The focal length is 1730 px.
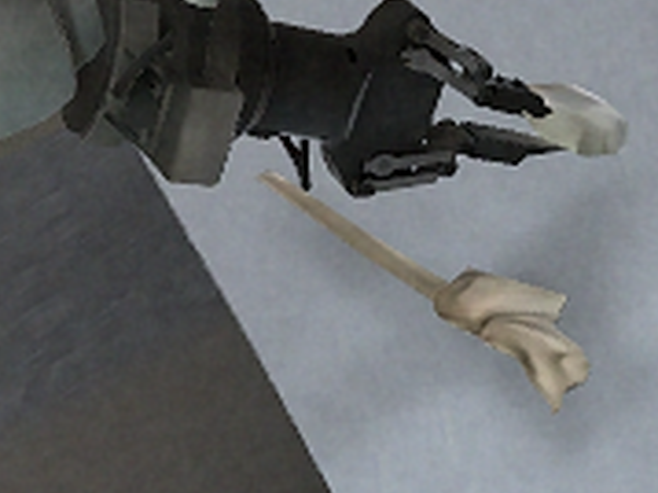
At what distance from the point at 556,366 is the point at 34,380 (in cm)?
99.6

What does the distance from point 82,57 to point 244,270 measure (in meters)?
0.272

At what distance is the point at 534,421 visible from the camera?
0.837 m

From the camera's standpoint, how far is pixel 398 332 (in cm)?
89.3

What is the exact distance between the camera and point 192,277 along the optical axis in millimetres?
1758

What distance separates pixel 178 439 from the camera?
1.624 metres

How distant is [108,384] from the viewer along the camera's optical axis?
1.692 m

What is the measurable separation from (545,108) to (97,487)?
2.945ft

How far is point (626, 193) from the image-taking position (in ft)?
2.954

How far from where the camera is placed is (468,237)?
2.998 ft

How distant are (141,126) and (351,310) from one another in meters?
0.258

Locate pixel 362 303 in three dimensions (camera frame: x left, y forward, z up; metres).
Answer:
(-0.017, 0.912, -0.030)

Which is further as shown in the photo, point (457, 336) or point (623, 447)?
point (457, 336)

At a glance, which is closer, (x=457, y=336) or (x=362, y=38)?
(x=362, y=38)

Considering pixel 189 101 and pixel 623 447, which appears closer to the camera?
pixel 189 101

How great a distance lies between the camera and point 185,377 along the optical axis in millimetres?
1672

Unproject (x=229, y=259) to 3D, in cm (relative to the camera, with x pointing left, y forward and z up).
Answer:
(5.5, 96.2, -0.7)

